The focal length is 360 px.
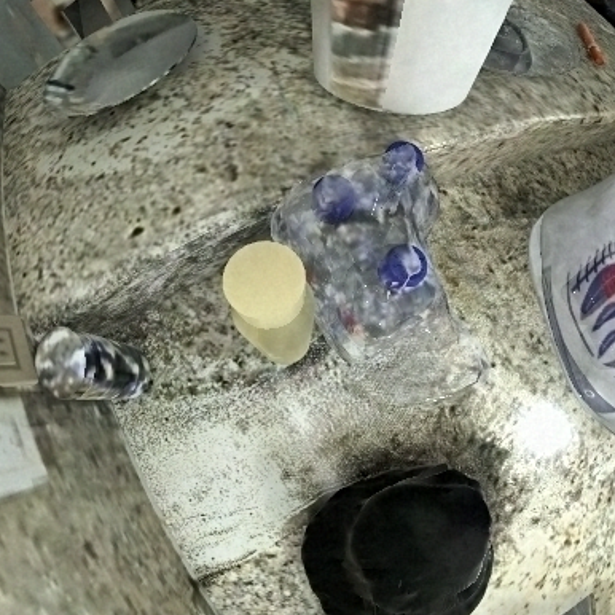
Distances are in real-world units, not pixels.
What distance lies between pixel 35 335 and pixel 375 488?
1.243ft

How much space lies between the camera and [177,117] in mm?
340

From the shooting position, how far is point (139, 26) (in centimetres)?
35.6

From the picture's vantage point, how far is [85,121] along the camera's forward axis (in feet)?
1.145

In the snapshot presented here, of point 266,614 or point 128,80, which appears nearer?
point 266,614

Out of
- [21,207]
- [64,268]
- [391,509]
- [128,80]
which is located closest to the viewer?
[391,509]

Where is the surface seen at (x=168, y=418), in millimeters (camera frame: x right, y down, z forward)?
(-163, 125, 384)

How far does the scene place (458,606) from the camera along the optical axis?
0.241 metres

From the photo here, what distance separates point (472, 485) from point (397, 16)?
0.375 meters

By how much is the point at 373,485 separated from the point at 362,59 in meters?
0.407

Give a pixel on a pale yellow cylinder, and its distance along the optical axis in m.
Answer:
(265,316), 0.178 m

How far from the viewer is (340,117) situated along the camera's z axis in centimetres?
33.3

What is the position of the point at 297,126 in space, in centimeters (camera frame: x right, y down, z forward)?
(-0.9, -18.1, 33.1)

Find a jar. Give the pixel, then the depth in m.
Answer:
[125, 375], 0.337 m

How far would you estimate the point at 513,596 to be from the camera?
0.319 m

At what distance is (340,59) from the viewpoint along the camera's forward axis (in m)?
0.283

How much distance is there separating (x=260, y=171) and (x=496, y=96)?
29.7 centimetres

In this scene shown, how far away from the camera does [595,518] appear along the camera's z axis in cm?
33.9

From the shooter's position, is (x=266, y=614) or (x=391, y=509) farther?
(x=266, y=614)

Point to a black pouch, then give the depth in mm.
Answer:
[407,555], 229 mm

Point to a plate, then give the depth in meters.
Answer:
(102, 74), 0.361 meters
